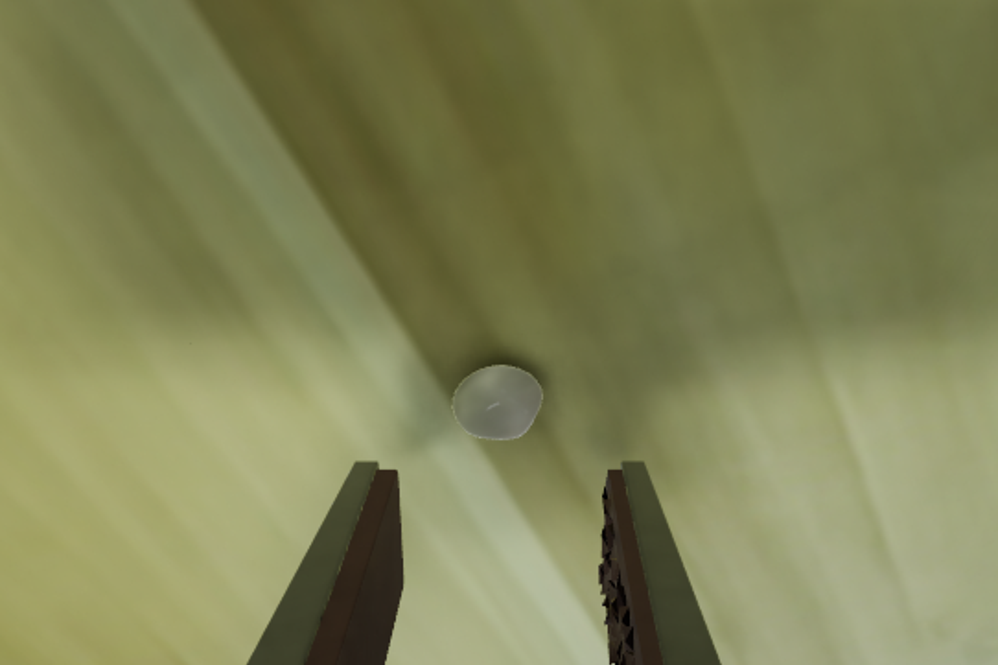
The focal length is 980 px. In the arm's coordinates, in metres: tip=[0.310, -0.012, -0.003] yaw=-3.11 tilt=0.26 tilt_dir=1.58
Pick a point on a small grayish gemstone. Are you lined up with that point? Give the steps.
Small grayish gemstone: pixel (492, 391)
Where the gripper would land: (504, 438)
Offset right in the image ≈ -0.002 m
Offset up in the image ≈ 0.009 m
Image right, in the arm's axes = (cos(yaw), sin(yaw)) = (cos(-3.11), sin(-3.11)) = (-1.000, -0.032)
Image up, in the arm's axes = (-sin(yaw), cos(yaw)) = (0.032, -1.000)
Move = offset right × image right + offset up × image up = -0.002 × (-1.000, -0.032) + 0.009 × (0.032, -1.000) = (0.002, -0.009) m
Goal = tip + move = (0.310, -0.012) + (0.002, -0.009) = (0.312, -0.021) m
Length of the move = √(0.002² + (-0.009)²) = 0.009 m
Lined up (within 0.02 m)? 0.009 < 0.02, so yes
